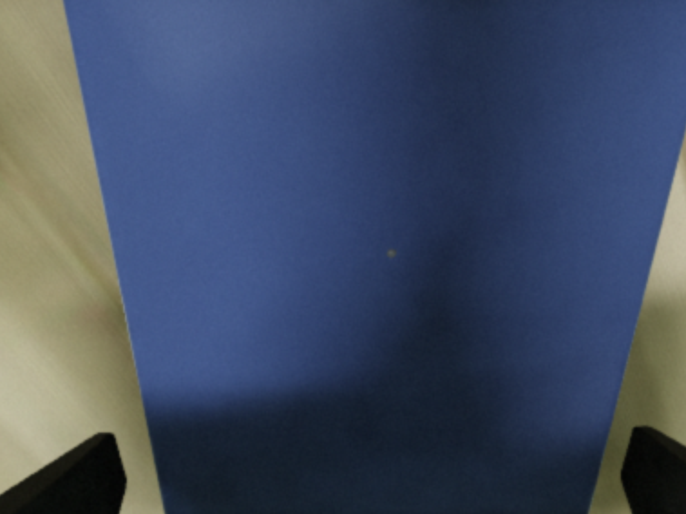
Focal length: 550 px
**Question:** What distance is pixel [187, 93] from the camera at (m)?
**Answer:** 0.064m

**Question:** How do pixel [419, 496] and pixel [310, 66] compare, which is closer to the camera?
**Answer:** pixel [310, 66]

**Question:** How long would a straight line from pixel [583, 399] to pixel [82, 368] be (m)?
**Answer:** 0.114m

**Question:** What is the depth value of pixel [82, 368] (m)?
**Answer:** 0.136m

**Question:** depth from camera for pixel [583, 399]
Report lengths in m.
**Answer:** 0.081m

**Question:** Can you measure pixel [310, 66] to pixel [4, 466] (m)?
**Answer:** 0.147m

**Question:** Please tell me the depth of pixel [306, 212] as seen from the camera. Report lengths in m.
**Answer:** 0.070m

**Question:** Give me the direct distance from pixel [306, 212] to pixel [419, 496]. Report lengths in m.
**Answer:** 0.052m

